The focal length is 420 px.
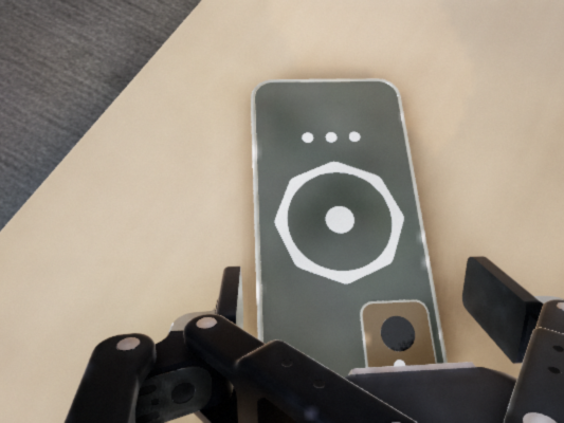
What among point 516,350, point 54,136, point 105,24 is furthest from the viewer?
point 105,24

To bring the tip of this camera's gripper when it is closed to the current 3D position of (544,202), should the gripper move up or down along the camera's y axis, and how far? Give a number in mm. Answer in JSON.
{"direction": "up", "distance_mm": 28}

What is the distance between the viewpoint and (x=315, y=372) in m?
0.086

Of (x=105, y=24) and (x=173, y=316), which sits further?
(x=105, y=24)

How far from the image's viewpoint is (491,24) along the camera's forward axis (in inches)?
9.44

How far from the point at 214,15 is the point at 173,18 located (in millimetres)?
1044

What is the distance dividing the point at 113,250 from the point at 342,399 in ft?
0.452

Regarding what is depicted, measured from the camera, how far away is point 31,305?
177 millimetres

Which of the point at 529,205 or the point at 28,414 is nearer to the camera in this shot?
the point at 28,414

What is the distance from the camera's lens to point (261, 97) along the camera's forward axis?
0.668ft

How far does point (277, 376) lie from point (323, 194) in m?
0.112

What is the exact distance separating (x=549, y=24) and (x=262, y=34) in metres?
0.167

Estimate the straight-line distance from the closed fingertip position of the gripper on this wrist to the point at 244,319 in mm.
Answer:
48

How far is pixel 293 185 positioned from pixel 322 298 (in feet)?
0.167

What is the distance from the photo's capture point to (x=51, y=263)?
0.600 ft

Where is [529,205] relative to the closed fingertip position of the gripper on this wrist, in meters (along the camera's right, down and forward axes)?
(0.092, -0.027, 0.028)

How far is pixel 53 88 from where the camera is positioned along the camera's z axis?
3.490ft

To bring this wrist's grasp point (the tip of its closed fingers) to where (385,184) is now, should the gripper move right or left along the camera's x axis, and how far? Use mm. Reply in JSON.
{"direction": "right", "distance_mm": 20}

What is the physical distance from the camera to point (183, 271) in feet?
0.602

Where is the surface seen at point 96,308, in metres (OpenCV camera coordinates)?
(-0.076, 0.040, 0.177)

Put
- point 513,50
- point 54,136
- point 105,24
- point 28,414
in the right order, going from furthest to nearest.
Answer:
point 105,24, point 54,136, point 513,50, point 28,414

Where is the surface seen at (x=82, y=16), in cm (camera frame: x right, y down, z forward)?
(-53.5, -52.2, 114.7)

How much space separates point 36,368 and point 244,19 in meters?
0.195

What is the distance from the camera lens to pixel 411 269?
0.578 ft

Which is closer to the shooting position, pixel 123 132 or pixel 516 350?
pixel 516 350

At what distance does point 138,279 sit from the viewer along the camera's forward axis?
0.182 meters

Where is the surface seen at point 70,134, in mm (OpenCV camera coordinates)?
(-503, -182, 1020)
